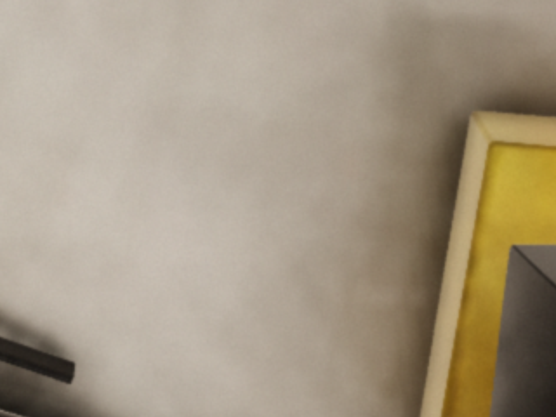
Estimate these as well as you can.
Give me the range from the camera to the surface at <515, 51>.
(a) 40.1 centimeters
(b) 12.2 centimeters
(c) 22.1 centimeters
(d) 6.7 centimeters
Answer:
c
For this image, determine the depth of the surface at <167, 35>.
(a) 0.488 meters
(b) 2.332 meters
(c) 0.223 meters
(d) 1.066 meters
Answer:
c
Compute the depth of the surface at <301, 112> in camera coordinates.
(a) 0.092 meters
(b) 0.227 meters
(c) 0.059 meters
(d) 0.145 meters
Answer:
b
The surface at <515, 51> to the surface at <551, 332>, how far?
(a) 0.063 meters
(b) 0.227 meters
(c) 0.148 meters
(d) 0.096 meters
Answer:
c
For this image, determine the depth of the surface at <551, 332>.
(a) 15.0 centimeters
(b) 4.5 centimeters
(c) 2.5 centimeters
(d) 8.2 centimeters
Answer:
d
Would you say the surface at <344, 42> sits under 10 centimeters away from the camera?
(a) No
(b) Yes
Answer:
a
